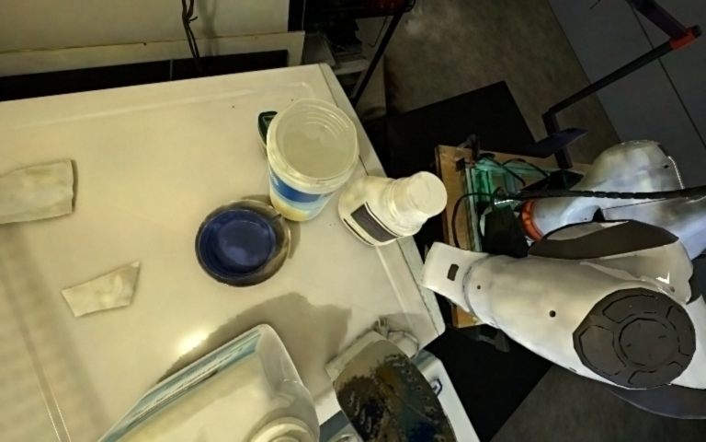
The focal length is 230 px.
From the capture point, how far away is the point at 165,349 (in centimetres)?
35.1

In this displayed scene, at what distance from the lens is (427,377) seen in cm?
56.1

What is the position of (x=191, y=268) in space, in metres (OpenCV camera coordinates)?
(-0.269, 0.079, 0.380)

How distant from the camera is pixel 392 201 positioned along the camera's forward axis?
306mm

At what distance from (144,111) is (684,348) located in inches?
27.10

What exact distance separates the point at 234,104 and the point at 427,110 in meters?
1.93

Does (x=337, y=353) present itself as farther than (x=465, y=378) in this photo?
No

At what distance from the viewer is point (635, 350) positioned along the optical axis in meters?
0.15

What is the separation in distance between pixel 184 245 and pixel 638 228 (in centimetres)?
57.0

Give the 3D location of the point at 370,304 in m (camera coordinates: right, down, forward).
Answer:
(0.037, 0.170, 0.468)

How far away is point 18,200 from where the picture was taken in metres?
0.31

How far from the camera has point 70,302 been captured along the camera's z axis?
1.066 feet

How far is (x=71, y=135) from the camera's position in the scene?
1.184ft

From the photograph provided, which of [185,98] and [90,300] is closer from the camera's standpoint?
[90,300]

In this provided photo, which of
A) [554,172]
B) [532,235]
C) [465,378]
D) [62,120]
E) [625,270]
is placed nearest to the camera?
[625,270]

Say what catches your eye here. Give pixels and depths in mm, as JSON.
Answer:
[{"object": "clothes iron", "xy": [380, 401], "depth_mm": 301}, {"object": "curled cream sheet", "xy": [34, 183], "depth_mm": 323}, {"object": "small cream sheet", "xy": [100, 292], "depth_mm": 332}, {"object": "white bottle", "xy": [353, 202], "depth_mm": 394}]

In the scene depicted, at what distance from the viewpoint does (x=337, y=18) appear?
883 mm

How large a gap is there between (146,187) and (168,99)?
0.17m
